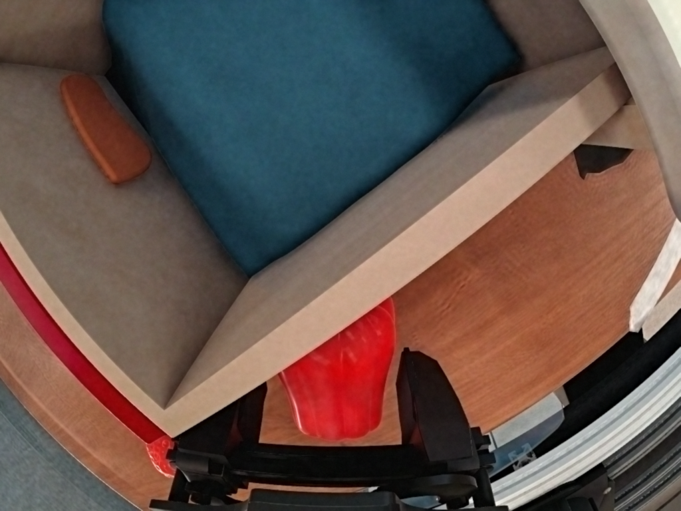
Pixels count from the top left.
**Is the surface at (493, 155) nearer to the camera than the surface at (628, 254), or the other way round?**
The surface at (493, 155)

**Could you check which is nearer to the camera, the surface at (473, 350) or the surface at (195, 227)?**
The surface at (195, 227)

**Give me the range from the camera to the surface at (49, 472). (in centimetres)**
Approx. 19.0 centimeters

**What's the camera depth reading for the surface at (567, 201) in centimetres?**
Approx. 11.9 centimeters

**what is distance of the surface at (101, 426) to the camera
(in centimetres)**
Approx. 17.6 centimeters

